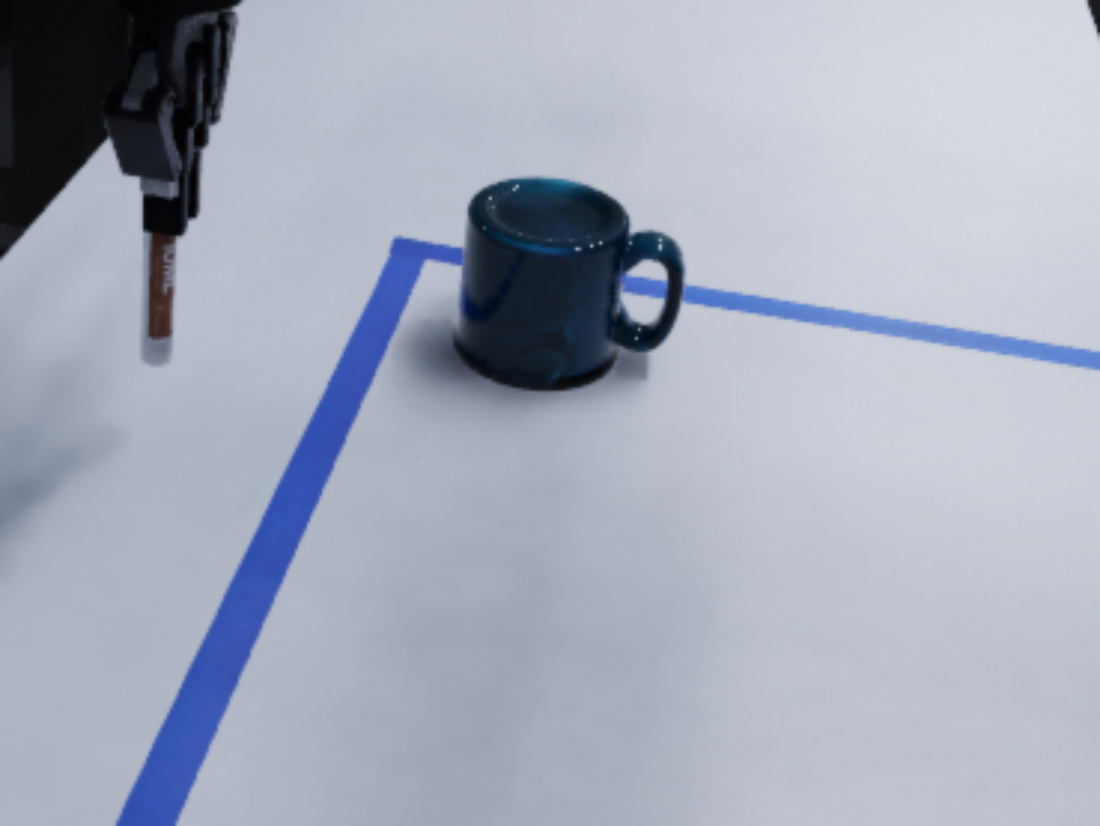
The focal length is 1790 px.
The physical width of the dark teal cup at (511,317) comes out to 12.9 cm.
